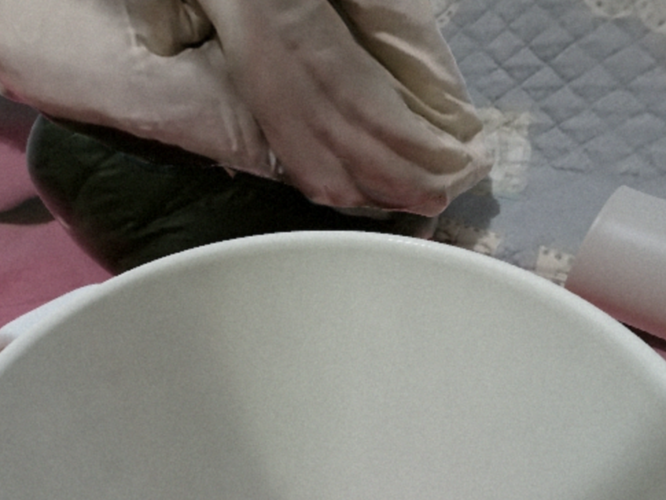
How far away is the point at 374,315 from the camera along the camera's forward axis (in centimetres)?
8.9

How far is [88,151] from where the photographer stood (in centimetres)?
27.0

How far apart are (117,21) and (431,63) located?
0.648 feet

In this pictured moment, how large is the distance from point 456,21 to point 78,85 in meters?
0.347

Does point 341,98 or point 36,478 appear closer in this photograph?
point 36,478

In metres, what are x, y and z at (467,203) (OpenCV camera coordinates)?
(0.116, -0.039, 0.397)

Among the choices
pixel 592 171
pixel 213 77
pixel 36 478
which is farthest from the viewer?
pixel 592 171

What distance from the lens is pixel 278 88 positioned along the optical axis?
0.277 m

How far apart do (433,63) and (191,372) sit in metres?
0.296

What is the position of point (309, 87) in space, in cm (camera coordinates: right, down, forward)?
(-1.5, -9.8, 27.8)

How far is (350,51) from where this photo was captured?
0.920ft

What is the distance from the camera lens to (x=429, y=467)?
9.4 cm

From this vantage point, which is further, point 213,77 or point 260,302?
point 213,77

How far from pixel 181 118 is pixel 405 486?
232 mm

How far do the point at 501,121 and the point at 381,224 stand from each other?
0.176 metres

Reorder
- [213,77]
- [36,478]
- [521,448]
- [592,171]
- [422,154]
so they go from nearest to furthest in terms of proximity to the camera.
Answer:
[36,478]
[521,448]
[213,77]
[422,154]
[592,171]

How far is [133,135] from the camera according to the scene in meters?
0.263

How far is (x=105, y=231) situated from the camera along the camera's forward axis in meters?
0.282

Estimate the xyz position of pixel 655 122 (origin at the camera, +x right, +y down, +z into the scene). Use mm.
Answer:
(240, -94, 352)

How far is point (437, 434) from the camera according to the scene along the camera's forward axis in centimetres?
9.1

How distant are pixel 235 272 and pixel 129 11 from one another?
242mm

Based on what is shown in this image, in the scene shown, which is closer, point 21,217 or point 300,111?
point 300,111

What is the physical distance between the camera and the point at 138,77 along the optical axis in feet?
0.819
